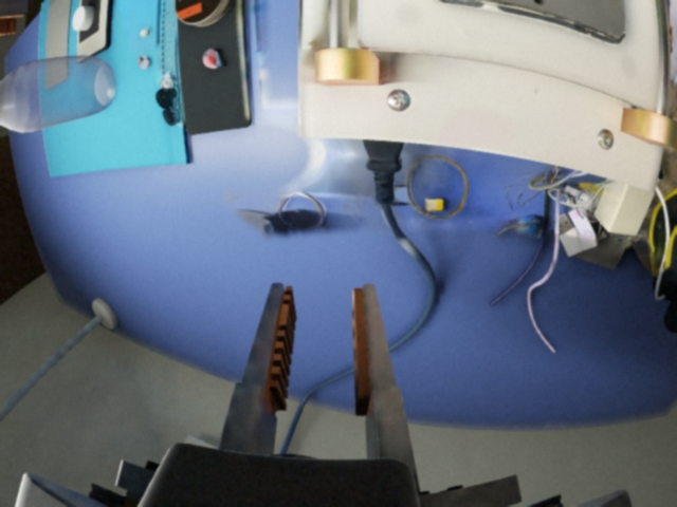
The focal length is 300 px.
**Question:** Work out how far the spot at (371,340) is from the white machine seen at (585,93). Measure in inches.
**Answer:** roughly 5.0 inches

**Question:** For this image, determine the depth of the power cord seen at (390,157). Measure in inches.
**Answer:** roughly 6.0 inches

**Question:** What's the camera's distance to the flat grey box seen at (604,257), in inches?
**Answer:** roughly 7.1 inches

**Question:** The power cord seen at (390,157) from the flat grey box seen at (604,257), distance, in inches?
**Answer:** roughly 7.9 inches

**Question:** Looking from the camera, how much further away is the spot at (4,266) than the spot at (237,104), in inches?
**Answer:** roughly 10.7 inches

**Question:** I'd like to know how much farther the spot at (187,43) is than the white machine seen at (585,93) from where the camera is. Measure in inches.
**Answer:** roughly 4.1 inches

